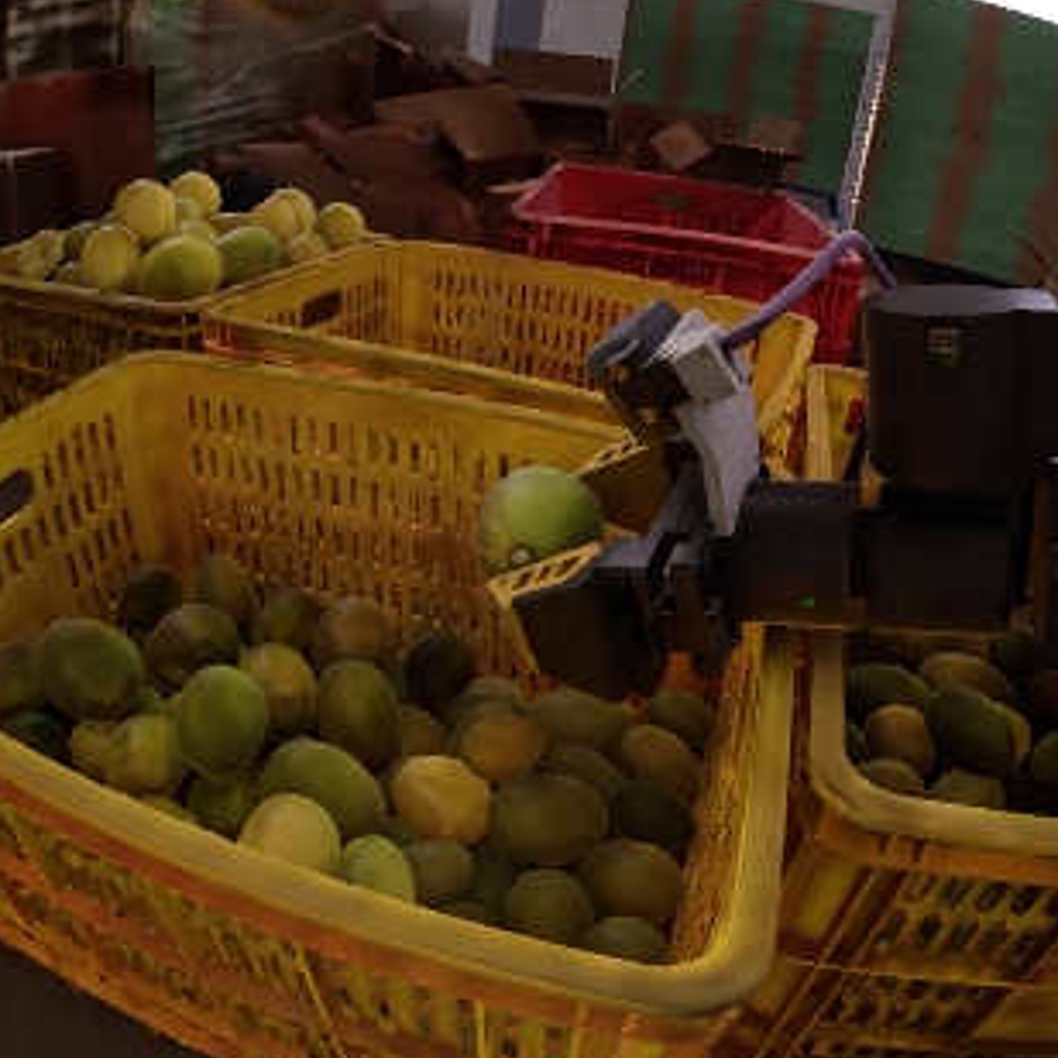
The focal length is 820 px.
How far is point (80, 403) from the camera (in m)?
0.459
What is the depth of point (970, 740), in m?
0.546
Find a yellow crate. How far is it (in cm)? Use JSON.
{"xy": [194, 929], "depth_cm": 25.1}
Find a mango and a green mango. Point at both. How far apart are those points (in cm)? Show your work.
Mango: pixel (12, 668), depth ≈ 39.0 cm
Green mango: pixel (516, 506), depth ≈ 32.6 cm
Offset in the image plane ≈ 34.9 cm
Depth offset = 39.0 - 32.6 = 6.4 cm
Total distance = sqrt(offset in the image plane^2 + depth offset^2) = sqrt(34.9^2 + 6.4^2) = 35.5 cm
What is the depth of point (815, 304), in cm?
91.3
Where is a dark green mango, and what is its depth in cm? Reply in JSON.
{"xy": [946, 716], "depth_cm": 56.3}
